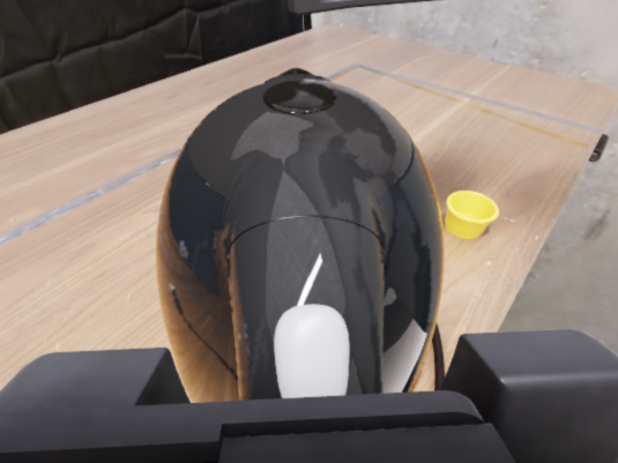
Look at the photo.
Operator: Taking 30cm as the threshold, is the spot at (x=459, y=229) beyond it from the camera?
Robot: yes
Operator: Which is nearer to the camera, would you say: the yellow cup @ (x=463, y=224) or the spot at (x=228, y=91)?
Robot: yellow cup @ (x=463, y=224)
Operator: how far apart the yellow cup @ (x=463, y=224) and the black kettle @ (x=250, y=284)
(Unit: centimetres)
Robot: 35.0
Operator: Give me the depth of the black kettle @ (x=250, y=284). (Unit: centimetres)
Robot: 8.5
